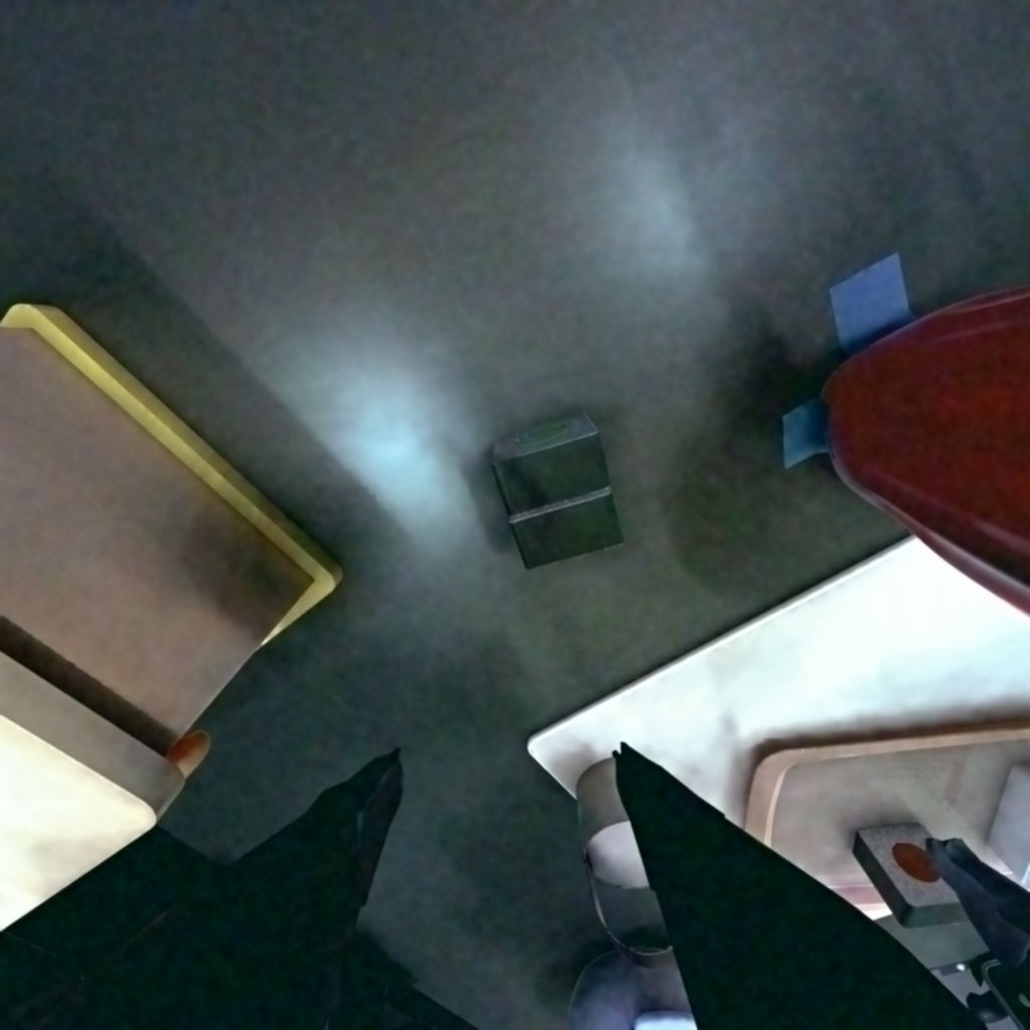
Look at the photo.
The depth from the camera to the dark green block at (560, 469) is 14 centimeters.
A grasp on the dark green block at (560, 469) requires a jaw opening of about 4 centimeters.
